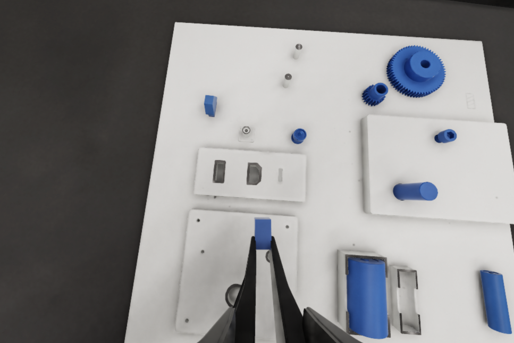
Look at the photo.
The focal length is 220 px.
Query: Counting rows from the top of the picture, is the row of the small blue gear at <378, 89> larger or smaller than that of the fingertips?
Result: smaller
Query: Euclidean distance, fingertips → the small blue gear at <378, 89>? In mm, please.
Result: 250 mm
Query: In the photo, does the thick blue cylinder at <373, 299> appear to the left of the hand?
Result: no
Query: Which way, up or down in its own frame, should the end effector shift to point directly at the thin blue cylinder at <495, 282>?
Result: down
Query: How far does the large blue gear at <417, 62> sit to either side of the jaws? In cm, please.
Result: 17.7 cm to the right
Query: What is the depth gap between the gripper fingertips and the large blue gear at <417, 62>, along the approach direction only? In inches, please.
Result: 7.8 in
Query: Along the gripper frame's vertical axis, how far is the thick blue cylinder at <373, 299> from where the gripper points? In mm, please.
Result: 79 mm down
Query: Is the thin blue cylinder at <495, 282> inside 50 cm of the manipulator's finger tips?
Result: yes
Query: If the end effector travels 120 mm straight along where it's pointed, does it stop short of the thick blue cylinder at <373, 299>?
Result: no
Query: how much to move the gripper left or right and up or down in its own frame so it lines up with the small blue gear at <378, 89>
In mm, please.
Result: 136 mm to the right, 85 mm up
